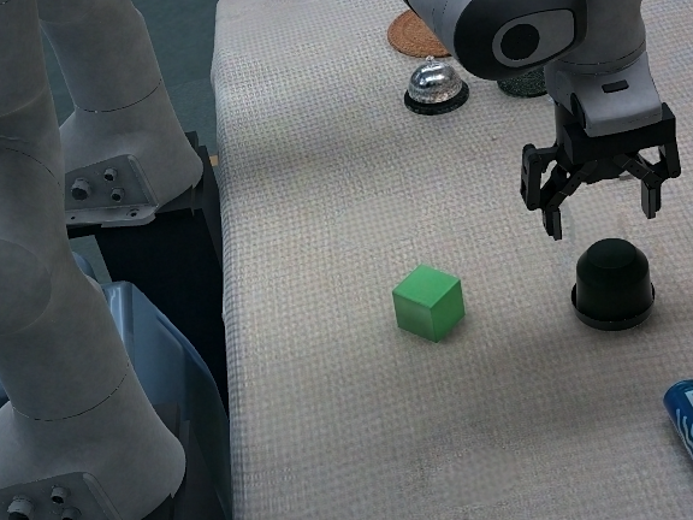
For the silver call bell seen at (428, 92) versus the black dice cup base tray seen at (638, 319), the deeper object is the silver call bell.
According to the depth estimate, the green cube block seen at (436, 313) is 1.28 m from the camera.
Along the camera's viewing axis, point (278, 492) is 1.19 m out.
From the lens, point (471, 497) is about 1.14 m away.
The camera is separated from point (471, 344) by 1.29 m.
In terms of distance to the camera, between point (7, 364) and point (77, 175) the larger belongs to point (77, 175).
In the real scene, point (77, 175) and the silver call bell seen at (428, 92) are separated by 0.45 m, point to point.
